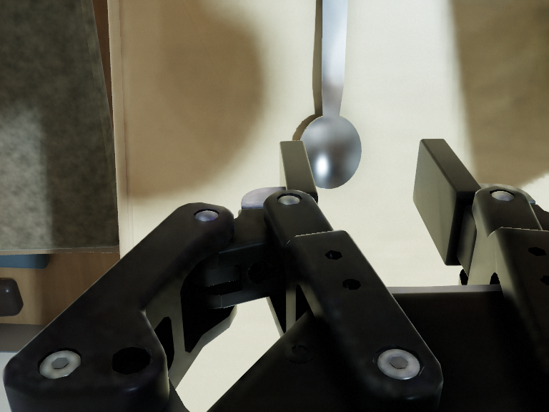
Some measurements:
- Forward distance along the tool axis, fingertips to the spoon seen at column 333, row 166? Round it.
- The spoon: 13 centimetres.
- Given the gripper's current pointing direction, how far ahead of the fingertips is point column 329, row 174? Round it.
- Point column 329, row 174: 13 centimetres.
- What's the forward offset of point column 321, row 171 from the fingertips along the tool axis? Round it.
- Point column 321, row 171: 13 centimetres.
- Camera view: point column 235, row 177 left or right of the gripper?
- Looks like left.
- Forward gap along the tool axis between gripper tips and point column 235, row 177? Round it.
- About 14 centimetres.
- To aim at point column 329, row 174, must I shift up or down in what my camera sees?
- Down in the wrist-cam view.
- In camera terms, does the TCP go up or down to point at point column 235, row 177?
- Down, in the image.
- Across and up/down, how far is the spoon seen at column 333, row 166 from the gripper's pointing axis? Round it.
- Move 1 centimetre right and 6 centimetres down.
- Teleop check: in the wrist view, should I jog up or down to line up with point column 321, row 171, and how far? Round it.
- A correction of 6 centimetres down.
